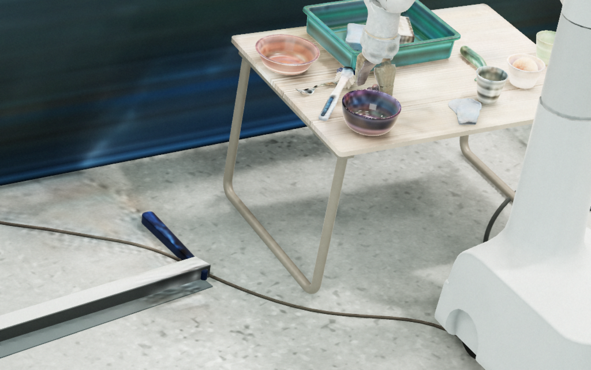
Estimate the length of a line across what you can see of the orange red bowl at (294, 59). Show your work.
True size ≈ 15.0 cm
Edges: (256, 50), (316, 59)
Size in the image = sqrt((316 - 256)^2 + (59 - 50)^2) = 61 px
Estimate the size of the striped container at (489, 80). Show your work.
True size ≈ 9.4 cm
Edges: (492, 66), (492, 103)
Size in the image = 103 - 66 = 37 px
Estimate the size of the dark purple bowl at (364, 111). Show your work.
True size ≈ 13.4 cm
Edges: (342, 112), (400, 112)
Size in the image = 400 - 342 = 58 px
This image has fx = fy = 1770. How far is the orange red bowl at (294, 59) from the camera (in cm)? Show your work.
Distance = focal length * true size / size in the image = 1770 * 15.0 / 61 = 435.2 cm
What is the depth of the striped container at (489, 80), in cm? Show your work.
Distance = focal length * true size / size in the image = 1770 * 9.4 / 37 = 449.7 cm
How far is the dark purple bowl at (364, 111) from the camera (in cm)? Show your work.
Distance = focal length * true size / size in the image = 1770 * 13.4 / 58 = 408.9 cm
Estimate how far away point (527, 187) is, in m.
4.013
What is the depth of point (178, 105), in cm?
477.6
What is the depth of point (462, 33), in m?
4.667
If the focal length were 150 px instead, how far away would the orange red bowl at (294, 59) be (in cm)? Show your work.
Distance = focal length * true size / size in the image = 150 * 15.0 / 61 = 36.9 cm
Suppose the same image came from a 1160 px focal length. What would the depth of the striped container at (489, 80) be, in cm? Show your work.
Distance = focal length * true size / size in the image = 1160 * 9.4 / 37 = 294.7 cm
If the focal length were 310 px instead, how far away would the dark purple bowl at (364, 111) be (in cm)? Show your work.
Distance = focal length * true size / size in the image = 310 * 13.4 / 58 = 71.6 cm
